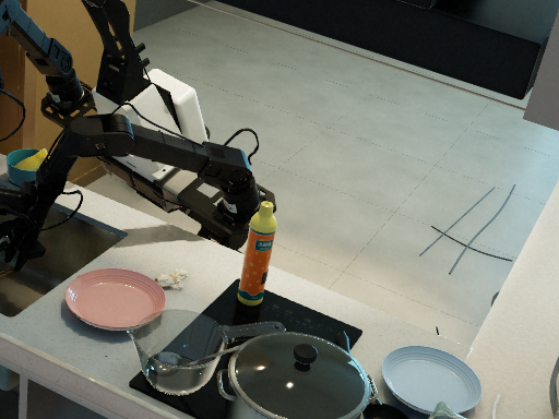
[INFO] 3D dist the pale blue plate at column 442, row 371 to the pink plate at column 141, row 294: 2.1 ft
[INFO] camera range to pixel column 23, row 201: 6.6 ft
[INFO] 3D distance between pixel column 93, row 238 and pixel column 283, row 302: 1.6 ft
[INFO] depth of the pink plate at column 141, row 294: 6.2 ft
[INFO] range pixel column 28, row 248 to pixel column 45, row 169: 0.7 ft
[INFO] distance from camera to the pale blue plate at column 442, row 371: 6.0 ft
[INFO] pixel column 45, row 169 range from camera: 6.5 ft
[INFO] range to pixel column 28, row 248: 6.8 ft
